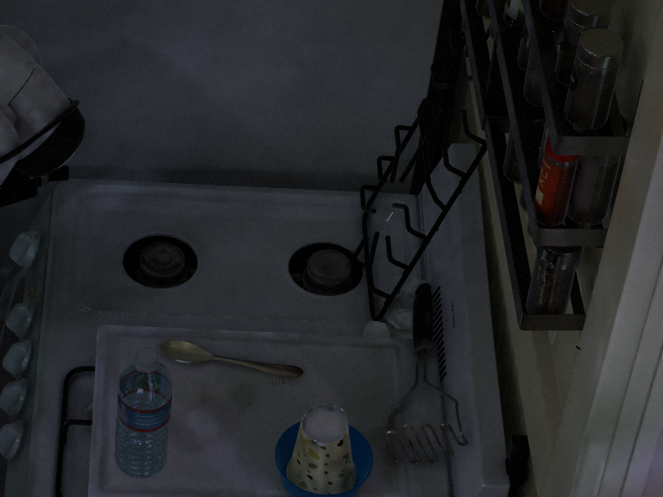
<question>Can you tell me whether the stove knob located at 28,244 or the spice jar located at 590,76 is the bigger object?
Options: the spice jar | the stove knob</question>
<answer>the spice jar</answer>
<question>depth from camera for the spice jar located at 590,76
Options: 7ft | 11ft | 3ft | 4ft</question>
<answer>7ft</answer>
